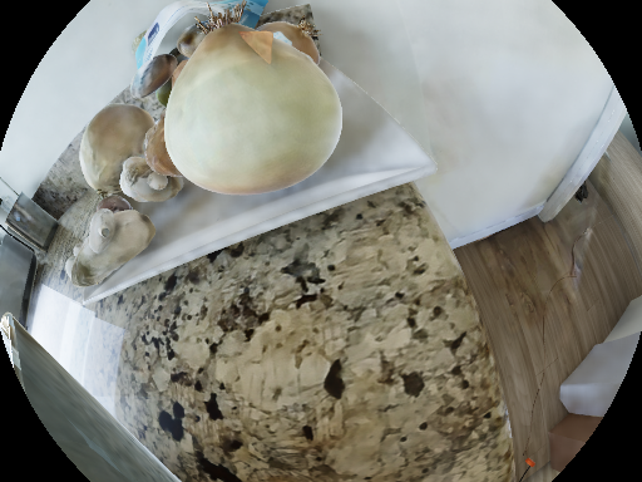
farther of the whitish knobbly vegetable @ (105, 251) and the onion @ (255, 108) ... the whitish knobbly vegetable
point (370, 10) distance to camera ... 20.2 centimeters
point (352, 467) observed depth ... 6.7 centimeters
